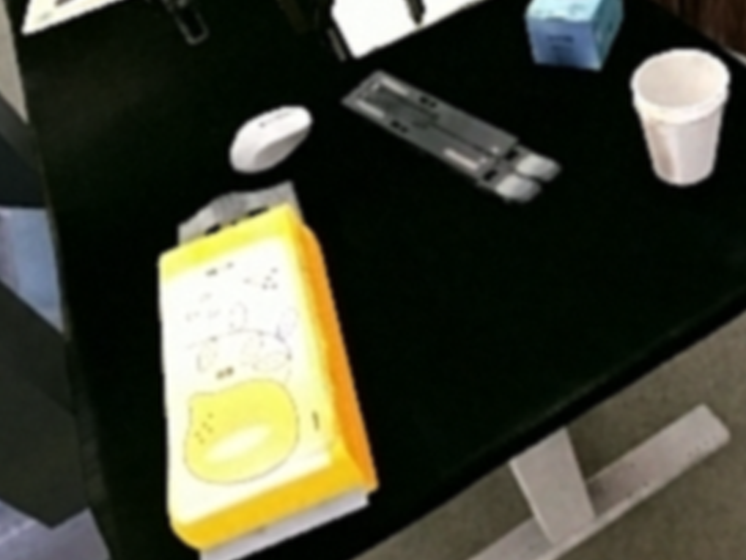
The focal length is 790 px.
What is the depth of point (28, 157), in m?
1.258
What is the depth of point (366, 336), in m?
0.688
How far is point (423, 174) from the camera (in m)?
0.799
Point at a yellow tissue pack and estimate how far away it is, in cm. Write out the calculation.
Pixel: (259, 440)
Edge pixels: (164, 396), (345, 352)
Span in the image = sqrt((345 - 164)**2 + (396 - 352)**2) = 186 px
Physical span ~ 14.2 cm
Distance from the camera = focal length * physical span / span in the image = 790 * 14.2 / 186 = 60.3 cm
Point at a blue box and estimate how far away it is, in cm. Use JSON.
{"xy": [566, 9], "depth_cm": 79.9}
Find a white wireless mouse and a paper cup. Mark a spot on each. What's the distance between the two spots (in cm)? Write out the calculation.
White wireless mouse: pixel (275, 141), depth ~ 85.4 cm
Paper cup: pixel (689, 91), depth ~ 69.3 cm
Offset in the image plane ~ 40.0 cm
Depth offset = 85.4 - 69.3 = 16.1 cm
Distance = sqrt(offset in the image plane**2 + depth offset**2) = sqrt(40.0**2 + 16.1**2) = 43.1 cm
